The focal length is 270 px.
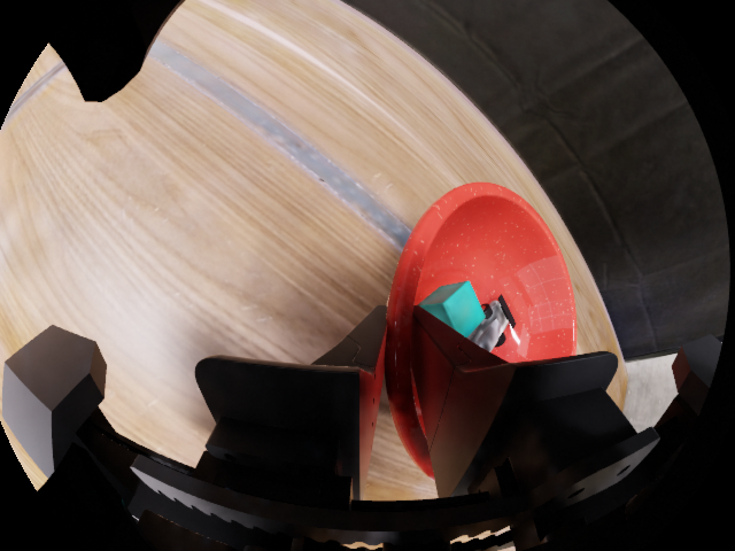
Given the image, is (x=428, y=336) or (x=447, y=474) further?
(x=428, y=336)

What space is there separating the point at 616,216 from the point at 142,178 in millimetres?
576

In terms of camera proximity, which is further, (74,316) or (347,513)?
(74,316)

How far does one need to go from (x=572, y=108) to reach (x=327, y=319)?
15.06 inches

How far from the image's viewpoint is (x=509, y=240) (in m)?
0.17

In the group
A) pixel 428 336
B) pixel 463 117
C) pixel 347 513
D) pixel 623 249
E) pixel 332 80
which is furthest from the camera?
pixel 623 249

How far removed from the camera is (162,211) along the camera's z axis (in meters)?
0.12

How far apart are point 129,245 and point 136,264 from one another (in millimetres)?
13

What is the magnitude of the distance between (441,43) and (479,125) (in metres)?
0.13

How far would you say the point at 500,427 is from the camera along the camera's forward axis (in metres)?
0.04

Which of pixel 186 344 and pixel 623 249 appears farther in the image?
pixel 623 249

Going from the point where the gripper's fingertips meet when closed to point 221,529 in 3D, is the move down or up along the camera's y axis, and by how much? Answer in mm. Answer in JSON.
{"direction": "down", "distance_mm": 26}

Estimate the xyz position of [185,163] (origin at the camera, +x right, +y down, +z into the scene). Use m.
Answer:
(-0.115, -0.071, 0.135)

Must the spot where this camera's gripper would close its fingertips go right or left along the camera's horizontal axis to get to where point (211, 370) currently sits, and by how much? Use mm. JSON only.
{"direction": "left", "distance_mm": 36}

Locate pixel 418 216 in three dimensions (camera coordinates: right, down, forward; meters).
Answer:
(0.041, -0.047, 0.210)

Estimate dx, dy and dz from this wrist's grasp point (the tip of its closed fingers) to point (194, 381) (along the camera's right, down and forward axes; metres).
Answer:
(-0.104, 0.040, 0.006)

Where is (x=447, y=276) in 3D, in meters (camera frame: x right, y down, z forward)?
(0.051, 0.000, 0.168)

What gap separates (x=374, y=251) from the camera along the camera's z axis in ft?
0.61

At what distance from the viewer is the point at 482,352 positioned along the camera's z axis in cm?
6.5

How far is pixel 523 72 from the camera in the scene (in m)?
0.23

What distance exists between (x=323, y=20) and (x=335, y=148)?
0.21 m

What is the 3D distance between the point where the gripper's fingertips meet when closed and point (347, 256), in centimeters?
7.4

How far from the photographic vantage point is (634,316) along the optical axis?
431 mm

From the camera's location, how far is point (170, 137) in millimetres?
131

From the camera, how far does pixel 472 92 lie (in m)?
0.30

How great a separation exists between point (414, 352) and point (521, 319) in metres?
0.14

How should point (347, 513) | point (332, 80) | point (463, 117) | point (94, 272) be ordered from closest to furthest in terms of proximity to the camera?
point (347, 513) → point (94, 272) → point (332, 80) → point (463, 117)
